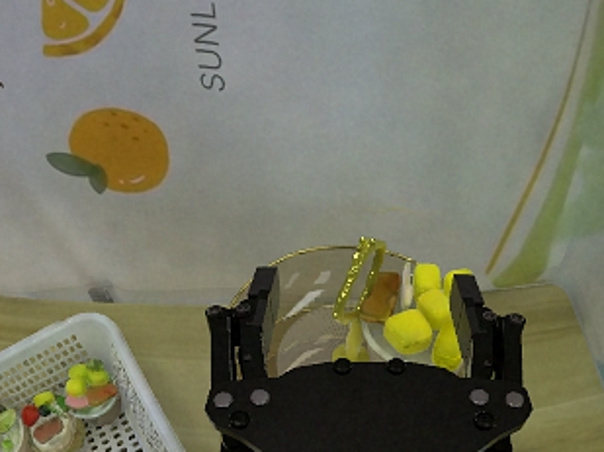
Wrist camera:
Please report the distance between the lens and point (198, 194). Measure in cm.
42.5 cm
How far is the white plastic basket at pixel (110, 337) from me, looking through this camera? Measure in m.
0.448 m
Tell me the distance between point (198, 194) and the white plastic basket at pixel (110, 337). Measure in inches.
7.3 in
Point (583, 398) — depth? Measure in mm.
436 mm
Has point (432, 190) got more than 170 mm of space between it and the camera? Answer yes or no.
Yes
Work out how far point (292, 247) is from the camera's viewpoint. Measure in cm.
51.2 cm
